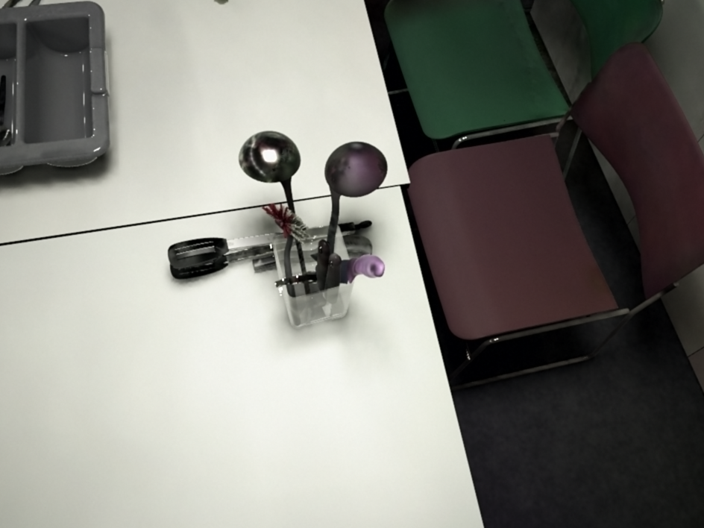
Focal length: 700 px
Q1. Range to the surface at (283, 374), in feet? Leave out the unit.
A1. 3.7

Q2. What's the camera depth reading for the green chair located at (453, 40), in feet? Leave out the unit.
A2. 5.7

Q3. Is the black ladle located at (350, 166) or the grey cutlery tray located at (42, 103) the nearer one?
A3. black ladle

